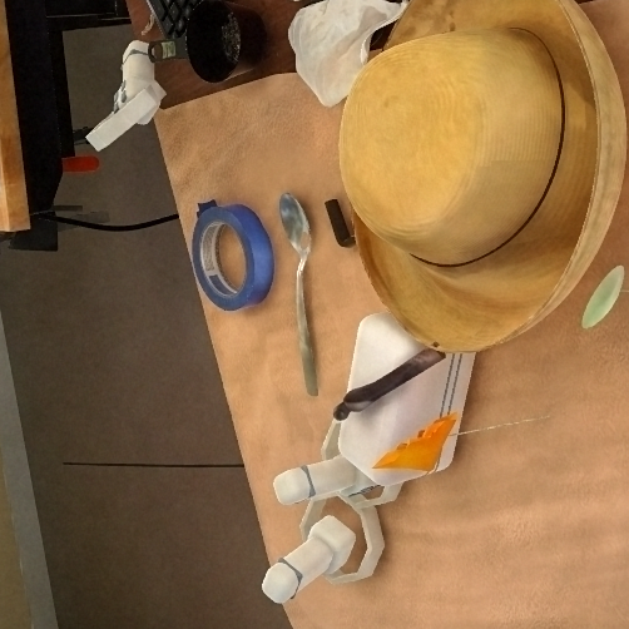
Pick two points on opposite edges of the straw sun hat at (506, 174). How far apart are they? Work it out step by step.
Physical span ≈ 22.4 cm
Edges: (359, 71), (602, 242)
Span in pixels = √((602 - 359)² + (242 - 71)²) = 297 px
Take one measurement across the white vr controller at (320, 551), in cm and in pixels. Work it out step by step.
Physical span ≈ 7.3 cm
Edges: (307, 507), (329, 581)
Span in pixels = √((329 - 307)² + (581 - 507)²) = 77 px
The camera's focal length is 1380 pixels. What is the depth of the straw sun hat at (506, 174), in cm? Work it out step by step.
Distance from the camera = focal length · physical span / span in pixels = 1380 · 22.4 / 297 = 104.1 cm
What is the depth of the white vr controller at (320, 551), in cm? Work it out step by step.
Distance from the camera = focal length · physical span / span in pixels = 1380 · 7.3 / 77 = 130.8 cm
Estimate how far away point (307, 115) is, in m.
1.30
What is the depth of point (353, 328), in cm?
129.9
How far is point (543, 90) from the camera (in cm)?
99.8
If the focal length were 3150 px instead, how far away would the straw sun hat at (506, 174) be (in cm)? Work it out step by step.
Distance from the camera = focal length · physical span / span in pixels = 3150 · 22.4 / 297 = 237.6 cm
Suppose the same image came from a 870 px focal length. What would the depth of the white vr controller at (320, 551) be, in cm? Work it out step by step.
Distance from the camera = focal length · physical span / span in pixels = 870 · 7.3 / 77 = 82.5 cm
